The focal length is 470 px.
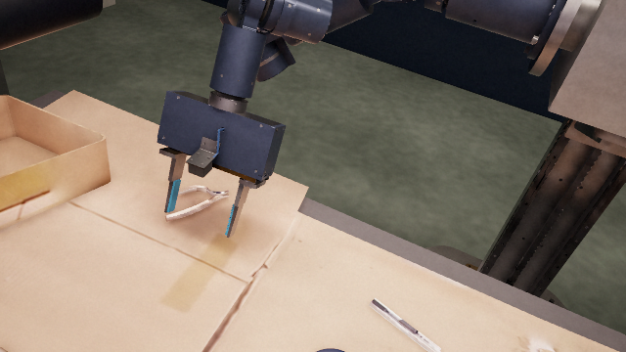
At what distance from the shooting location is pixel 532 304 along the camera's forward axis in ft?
2.680

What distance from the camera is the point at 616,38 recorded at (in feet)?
1.776

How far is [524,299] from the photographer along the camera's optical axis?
2.699ft

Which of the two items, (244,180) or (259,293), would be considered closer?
(244,180)

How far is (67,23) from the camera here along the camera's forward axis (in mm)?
852

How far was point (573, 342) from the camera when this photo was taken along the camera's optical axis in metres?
0.764

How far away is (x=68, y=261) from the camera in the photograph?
72.1 cm

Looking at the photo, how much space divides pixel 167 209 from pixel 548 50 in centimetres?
54.5

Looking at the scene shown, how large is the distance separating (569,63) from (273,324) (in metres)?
0.541

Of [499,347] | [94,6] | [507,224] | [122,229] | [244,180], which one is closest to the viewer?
[244,180]

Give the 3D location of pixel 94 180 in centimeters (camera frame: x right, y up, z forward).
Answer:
(-39.0, -0.8, 83.9)

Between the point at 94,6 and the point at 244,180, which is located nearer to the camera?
the point at 244,180

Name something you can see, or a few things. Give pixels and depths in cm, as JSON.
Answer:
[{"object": "white pliers", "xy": [218, 197], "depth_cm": 87.4}]

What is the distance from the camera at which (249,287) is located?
74.0 centimetres

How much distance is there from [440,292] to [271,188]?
0.372 metres

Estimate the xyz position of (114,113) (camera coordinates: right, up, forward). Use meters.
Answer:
(-0.439, 0.138, 1.043)

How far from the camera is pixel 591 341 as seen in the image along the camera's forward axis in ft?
2.530

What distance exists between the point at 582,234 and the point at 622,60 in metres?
0.504
